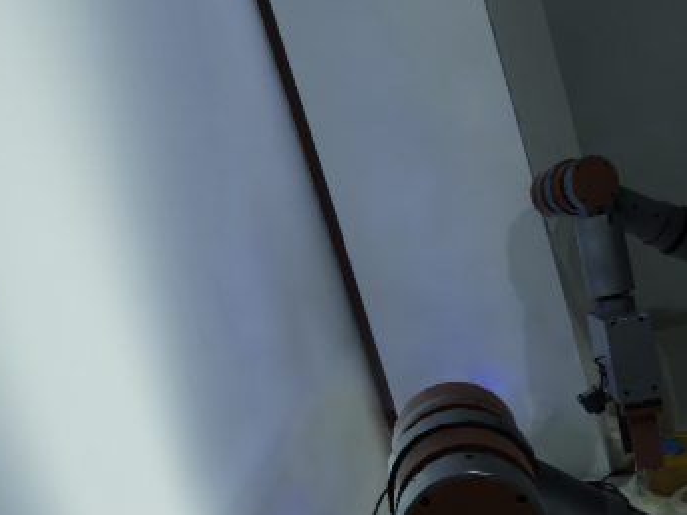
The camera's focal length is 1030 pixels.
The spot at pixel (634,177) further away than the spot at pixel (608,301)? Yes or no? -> yes
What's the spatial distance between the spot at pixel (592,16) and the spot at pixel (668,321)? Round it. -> about 2 ft
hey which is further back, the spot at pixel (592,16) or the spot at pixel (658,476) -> the spot at pixel (592,16)
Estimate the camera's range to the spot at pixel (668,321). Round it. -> about 7 ft
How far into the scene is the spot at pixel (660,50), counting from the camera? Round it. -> about 7 ft
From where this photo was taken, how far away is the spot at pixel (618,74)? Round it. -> about 7 ft
